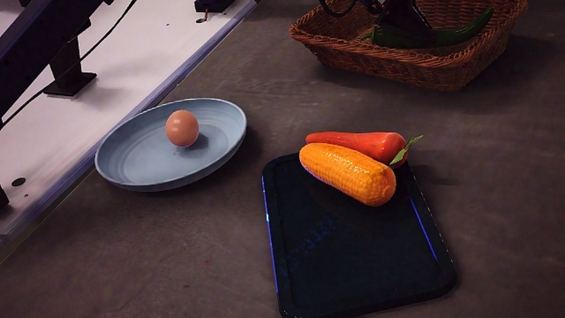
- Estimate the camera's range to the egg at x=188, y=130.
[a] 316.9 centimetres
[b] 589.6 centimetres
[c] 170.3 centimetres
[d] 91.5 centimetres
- d
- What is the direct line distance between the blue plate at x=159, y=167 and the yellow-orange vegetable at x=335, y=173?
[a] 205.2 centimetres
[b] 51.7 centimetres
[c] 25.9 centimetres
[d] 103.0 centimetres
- c
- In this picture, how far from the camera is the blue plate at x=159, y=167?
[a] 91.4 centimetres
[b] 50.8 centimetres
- a
